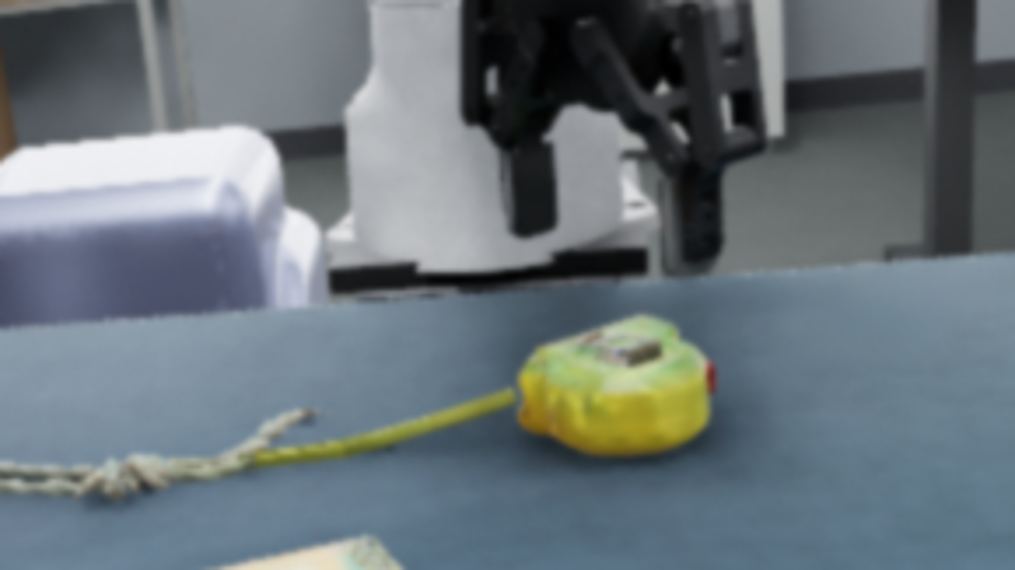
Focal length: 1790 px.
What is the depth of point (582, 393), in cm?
70.2
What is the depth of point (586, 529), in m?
0.653
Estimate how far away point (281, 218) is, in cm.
127.9
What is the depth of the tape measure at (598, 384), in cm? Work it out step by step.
Actual span ≈ 8.1 cm
Opposite edges: (518, 384), (716, 384)
Span in the image = 716 − 518 = 198 px
Distance from the camera = focal length × actual span ÷ span in the image = 1790 × 8.1 ÷ 198 = 73.2 cm
